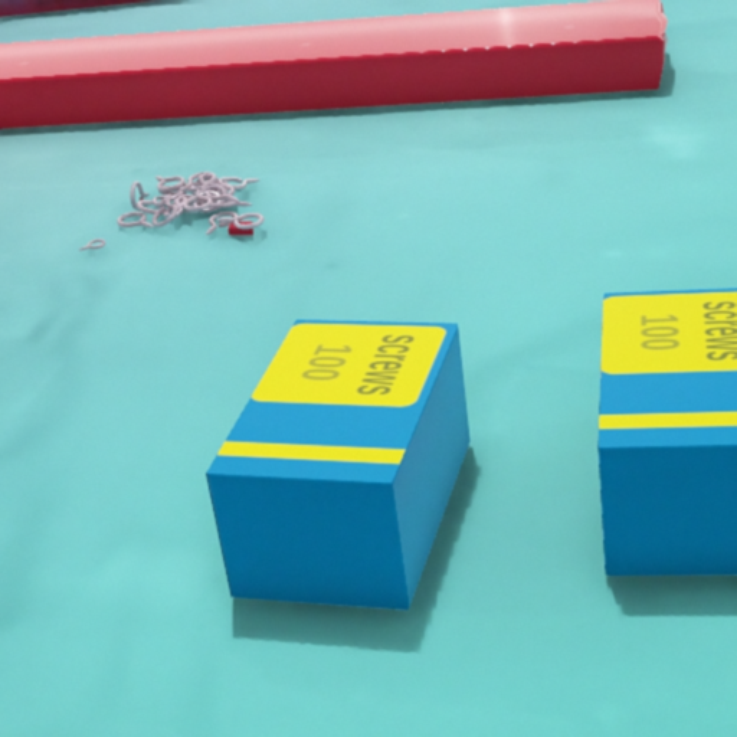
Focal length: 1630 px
What distance is the red strip seen at (406, 61) from the camera at? -> About 0.531 meters.
Tell me the distance from the viewpoint to the blue yellow box seen at (373, 395). -> About 0.325 meters.
Would you say pixel (736, 295) lies more than 0.8 meters from where the camera is? -> No.
how far between the red strip seen at (406, 61) and the blue yellow box seen at (373, 395) -> About 0.231 meters.
If I drew a straight line from pixel (697, 303) to pixel (736, 295), how long would it be? -> About 0.008 meters.
Which of pixel (429, 45) and pixel (697, 303) is at the greater distance from the camera? -> Pixel (429, 45).
Please tell me the depth of pixel (659, 446) as seen from the camera. -> About 0.298 meters.
Tell me how far into the scene pixel (415, 531) sits, measured from the camera. -> About 0.316 meters.
